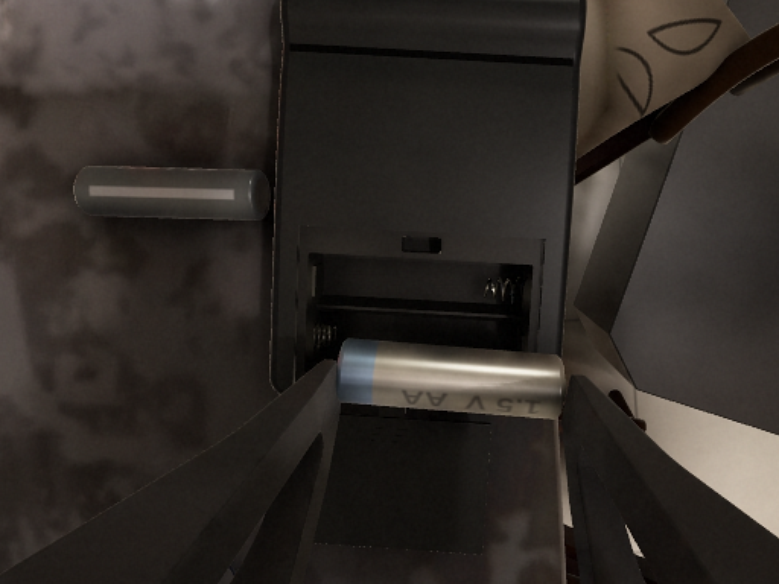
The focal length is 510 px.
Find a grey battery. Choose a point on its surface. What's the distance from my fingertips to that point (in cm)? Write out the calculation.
Where the fingertips would meet: at (452, 389), depth ≈ 11.1 cm
Grey battery: at (117, 199), depth ≈ 13.7 cm
Ahead = object depth - fingertip depth = 13.7 - 11.1 = 2.6 cm
Right of the fingertips ≈ -9.0 cm
Down from the fingertips ≈ -4.4 cm
Total distance = sqrt(ahead^2 + right^2 + down^2) = sqrt(2.6^2 + (-9.0)^2 + (-4.4)^2) = 10.3 cm
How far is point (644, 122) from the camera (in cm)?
45.1
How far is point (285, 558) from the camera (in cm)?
8.8
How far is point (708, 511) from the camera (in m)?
0.063
